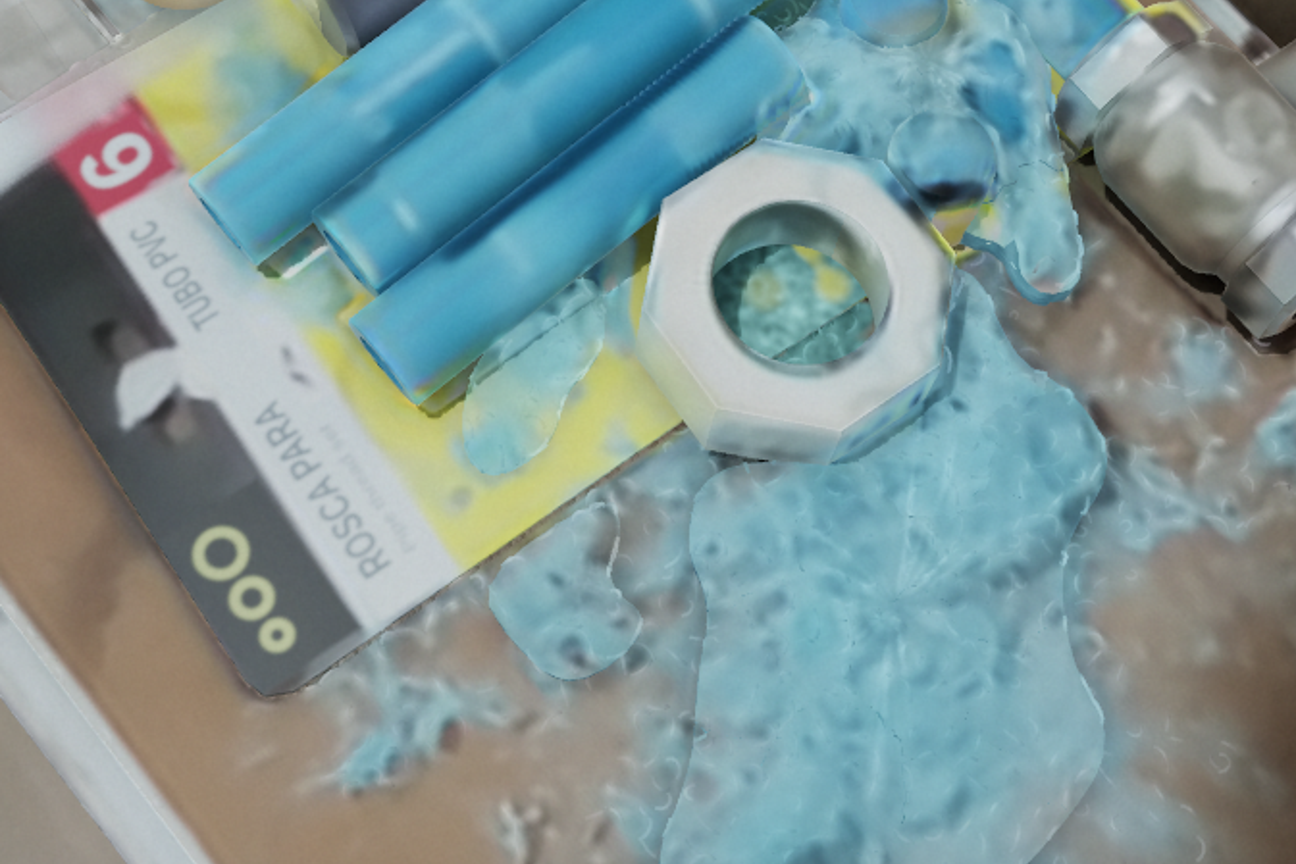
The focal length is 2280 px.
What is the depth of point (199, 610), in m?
0.421
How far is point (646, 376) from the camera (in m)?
0.444
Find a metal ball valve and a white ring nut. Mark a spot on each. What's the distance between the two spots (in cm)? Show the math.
Metal ball valve: at (1181, 127), depth ≈ 43.9 cm
White ring nut: at (761, 387), depth ≈ 41.9 cm
Offset in the image plane ≈ 9.5 cm
Depth offset = 43.9 − 41.9 = 2.0 cm
Distance = √(offset in the image plane² + depth offset²) = √(9.5² + 2.0²) = 9.7 cm
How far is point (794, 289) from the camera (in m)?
0.454
